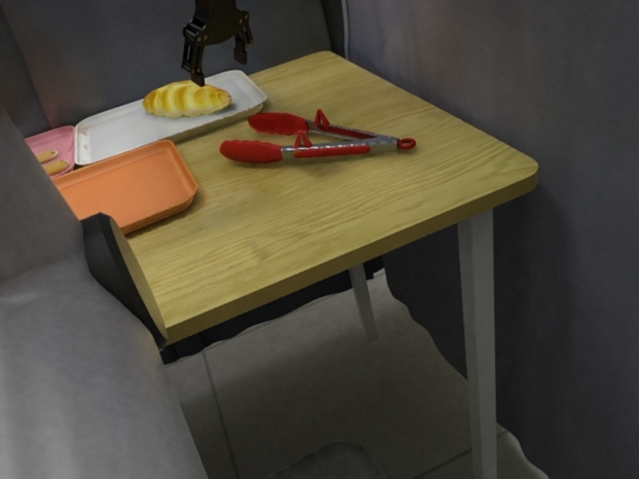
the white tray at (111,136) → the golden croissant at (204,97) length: 168 mm
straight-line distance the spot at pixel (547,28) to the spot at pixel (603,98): 88 mm
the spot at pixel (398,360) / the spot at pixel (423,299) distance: 253 mm
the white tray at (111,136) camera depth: 860 mm
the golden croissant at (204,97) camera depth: 837 mm
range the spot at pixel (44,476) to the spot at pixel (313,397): 1115 mm
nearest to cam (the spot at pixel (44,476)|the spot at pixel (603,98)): the spot at pixel (44,476)
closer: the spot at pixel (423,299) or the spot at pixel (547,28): the spot at pixel (547,28)
